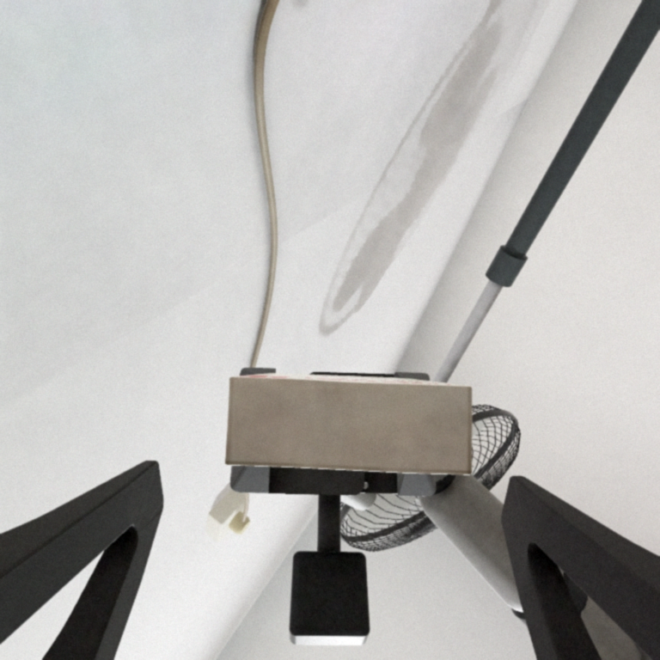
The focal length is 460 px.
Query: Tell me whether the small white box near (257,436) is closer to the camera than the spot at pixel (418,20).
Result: Yes
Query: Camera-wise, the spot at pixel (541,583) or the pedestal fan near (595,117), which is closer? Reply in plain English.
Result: Depth-wise, of the spot at pixel (541,583) and the pedestal fan near (595,117), the nearer is the spot at pixel (541,583).
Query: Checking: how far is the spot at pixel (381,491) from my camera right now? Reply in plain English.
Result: The z-distance from the camera to the spot at pixel (381,491) is 270 millimetres.
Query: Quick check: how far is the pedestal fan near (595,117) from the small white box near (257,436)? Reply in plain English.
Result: Measured in 3D, the distance from the pedestal fan near (595,117) to the small white box near (257,436) is 637 millimetres.
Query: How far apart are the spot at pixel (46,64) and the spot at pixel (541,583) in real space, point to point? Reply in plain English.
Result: The real-world distance between the spot at pixel (46,64) and the spot at pixel (541,583) is approximately 276 millimetres.
